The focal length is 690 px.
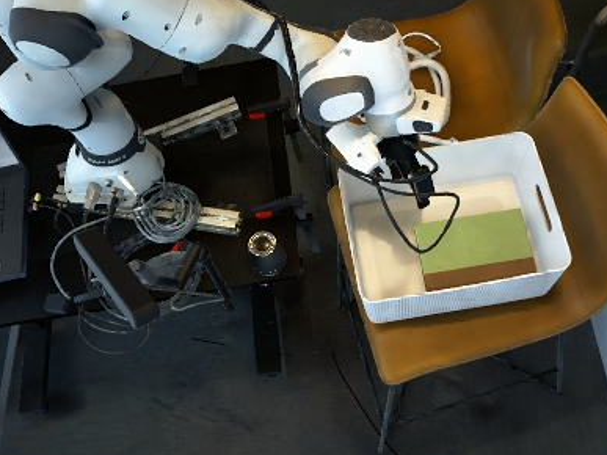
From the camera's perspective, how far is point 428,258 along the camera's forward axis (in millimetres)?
1373

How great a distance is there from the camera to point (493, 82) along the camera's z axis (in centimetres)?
158.7

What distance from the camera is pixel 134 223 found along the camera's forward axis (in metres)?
1.530

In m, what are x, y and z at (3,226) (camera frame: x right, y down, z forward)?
(-0.620, -0.002, 1.453)

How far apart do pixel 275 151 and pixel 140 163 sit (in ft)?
1.003

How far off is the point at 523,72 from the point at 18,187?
3.641 ft

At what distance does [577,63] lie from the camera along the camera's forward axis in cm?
190.3

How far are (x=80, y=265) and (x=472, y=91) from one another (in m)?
0.970

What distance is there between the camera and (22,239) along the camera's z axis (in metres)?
1.434

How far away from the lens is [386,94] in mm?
1037

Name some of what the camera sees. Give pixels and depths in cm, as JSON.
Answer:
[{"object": "steel cup", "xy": [270, 262], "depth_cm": 139.8}, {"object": "thick white rope", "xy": [413, 66], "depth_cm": 165.0}, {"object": "brown leather chair", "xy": [601, 185], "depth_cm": 120.5}]

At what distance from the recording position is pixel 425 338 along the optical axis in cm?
133.2

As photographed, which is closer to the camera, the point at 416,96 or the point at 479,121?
the point at 416,96

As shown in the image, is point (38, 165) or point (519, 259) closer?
point (519, 259)

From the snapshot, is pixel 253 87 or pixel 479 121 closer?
pixel 479 121

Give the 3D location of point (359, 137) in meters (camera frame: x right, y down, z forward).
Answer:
(0.091, -0.145, 1.113)

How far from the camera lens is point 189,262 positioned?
47.14 inches

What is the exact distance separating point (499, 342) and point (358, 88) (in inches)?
23.51
